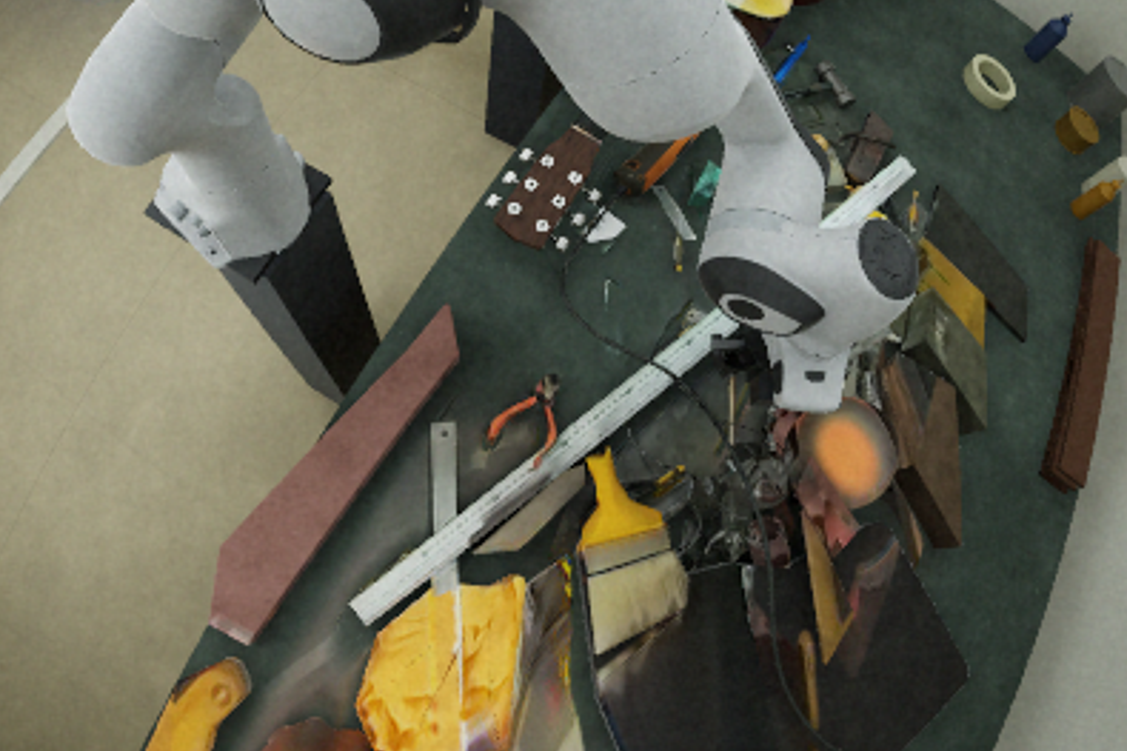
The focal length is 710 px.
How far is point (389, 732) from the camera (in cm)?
69.6
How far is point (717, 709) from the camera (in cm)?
72.0
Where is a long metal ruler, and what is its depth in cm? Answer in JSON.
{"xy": [554, 466], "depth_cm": 79.8}
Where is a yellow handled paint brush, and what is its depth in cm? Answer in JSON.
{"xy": [631, 609], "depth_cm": 72.2}
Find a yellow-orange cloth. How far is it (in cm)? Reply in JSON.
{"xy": [415, 678], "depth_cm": 71.6}
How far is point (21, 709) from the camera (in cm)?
131.2
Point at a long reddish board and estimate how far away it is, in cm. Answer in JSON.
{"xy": [346, 446], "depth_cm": 76.3}
